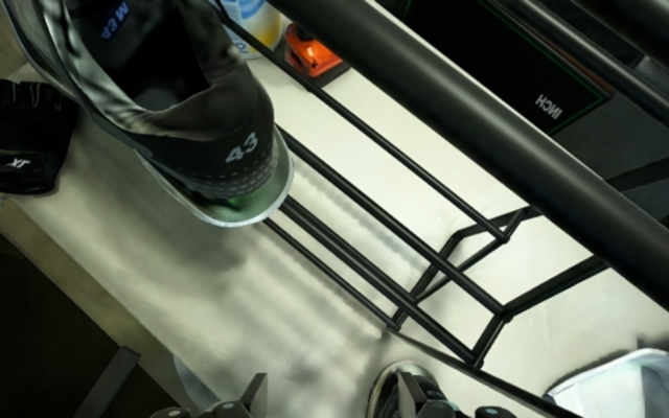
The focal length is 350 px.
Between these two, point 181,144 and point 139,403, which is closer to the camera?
point 181,144

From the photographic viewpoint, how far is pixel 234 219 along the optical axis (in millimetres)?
229

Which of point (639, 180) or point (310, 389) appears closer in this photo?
point (639, 180)

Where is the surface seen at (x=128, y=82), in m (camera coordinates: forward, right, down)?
(0.244, -0.145, -0.089)

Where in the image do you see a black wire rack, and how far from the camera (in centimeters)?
(520, 145), 5.2 centimeters

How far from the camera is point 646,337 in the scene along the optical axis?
20.11 inches

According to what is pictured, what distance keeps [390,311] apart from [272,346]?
16.6cm

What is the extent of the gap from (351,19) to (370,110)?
0.515m

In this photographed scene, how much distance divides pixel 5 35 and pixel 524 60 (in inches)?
79.00

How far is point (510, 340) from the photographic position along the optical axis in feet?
1.609

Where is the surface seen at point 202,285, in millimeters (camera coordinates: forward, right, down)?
(466, -178, 103)

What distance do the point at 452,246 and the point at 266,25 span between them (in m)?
0.416

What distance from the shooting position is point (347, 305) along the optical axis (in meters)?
0.479

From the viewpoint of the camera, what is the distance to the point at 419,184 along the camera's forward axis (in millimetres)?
530

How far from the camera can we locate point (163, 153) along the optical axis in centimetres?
17.7

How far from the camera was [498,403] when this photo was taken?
1.541 ft

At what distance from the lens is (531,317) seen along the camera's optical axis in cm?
50.1

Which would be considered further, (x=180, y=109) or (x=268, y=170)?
(x=268, y=170)
